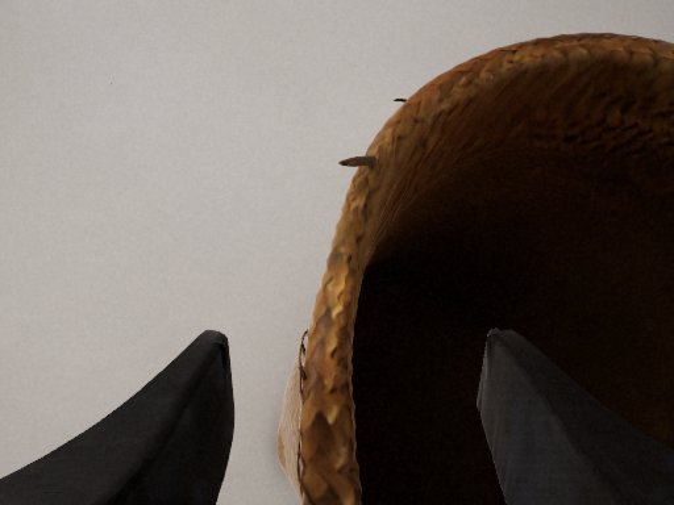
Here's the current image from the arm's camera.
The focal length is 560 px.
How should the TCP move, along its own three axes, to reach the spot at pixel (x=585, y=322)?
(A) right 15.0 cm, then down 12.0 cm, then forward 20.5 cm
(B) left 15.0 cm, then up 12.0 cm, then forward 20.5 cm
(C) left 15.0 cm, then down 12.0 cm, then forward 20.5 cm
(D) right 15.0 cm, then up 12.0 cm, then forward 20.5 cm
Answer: A
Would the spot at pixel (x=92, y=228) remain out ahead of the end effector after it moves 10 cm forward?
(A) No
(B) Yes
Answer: B
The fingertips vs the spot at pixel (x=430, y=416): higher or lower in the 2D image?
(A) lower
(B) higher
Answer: B
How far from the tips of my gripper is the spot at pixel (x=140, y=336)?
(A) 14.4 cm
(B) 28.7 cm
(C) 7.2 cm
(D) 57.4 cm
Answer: B
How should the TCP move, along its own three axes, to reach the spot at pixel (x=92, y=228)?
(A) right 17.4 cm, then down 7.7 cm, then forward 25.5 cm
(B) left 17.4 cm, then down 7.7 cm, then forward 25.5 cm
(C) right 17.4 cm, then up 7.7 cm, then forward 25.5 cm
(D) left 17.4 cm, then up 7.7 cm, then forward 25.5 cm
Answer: B
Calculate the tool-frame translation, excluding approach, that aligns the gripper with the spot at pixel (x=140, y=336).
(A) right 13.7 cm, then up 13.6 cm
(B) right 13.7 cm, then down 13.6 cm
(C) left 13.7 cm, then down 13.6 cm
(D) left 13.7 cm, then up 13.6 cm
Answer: C
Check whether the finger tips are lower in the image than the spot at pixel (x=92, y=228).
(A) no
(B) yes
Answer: B
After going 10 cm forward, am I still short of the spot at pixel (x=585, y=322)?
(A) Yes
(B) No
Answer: A
